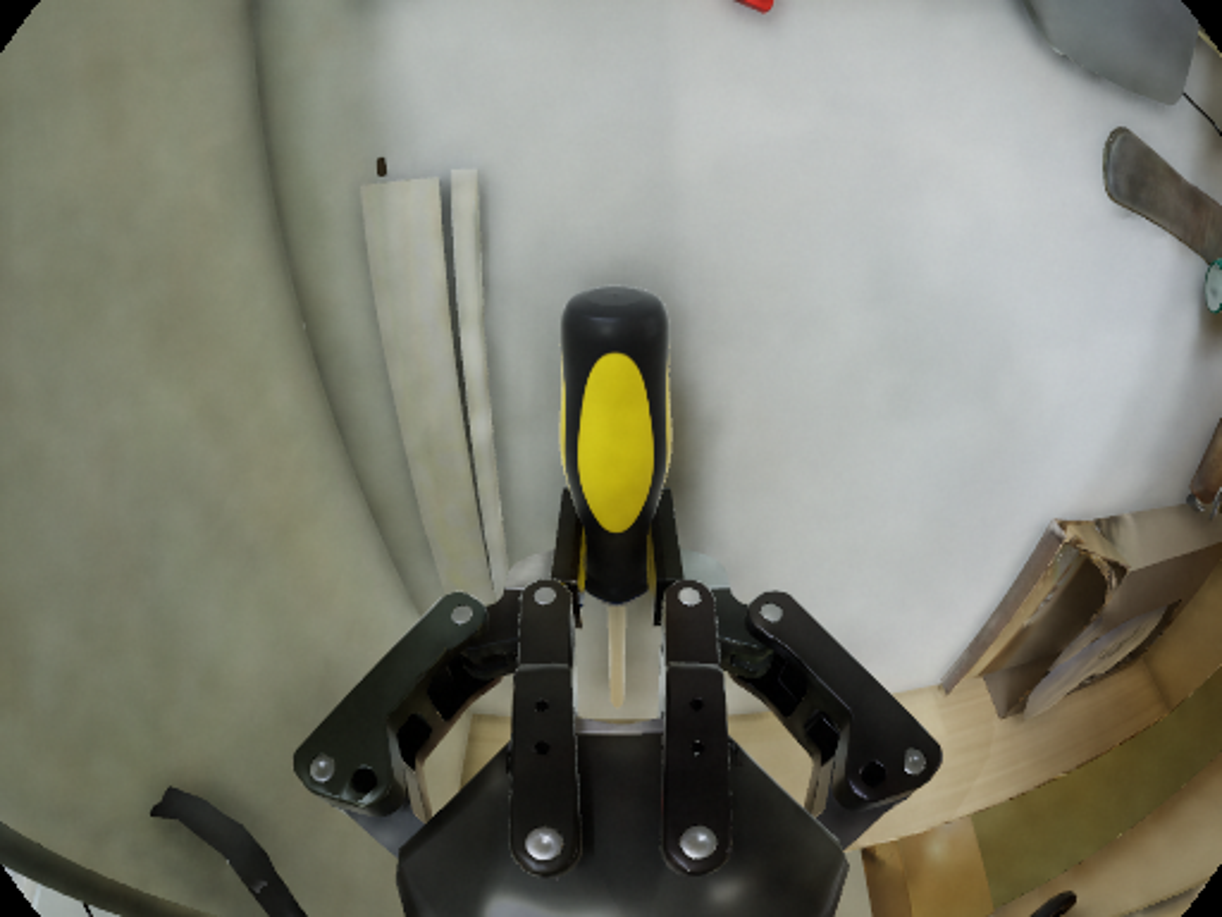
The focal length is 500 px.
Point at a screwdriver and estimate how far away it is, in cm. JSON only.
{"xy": [609, 368], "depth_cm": 10.0}
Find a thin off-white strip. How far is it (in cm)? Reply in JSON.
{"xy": [468, 204], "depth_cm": 10.6}
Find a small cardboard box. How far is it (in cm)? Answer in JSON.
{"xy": [1094, 624], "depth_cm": 16.4}
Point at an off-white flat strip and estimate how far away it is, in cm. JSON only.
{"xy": [433, 361], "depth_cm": 13.1}
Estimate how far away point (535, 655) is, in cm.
10.0
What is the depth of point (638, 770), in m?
0.082
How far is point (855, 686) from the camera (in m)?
0.090
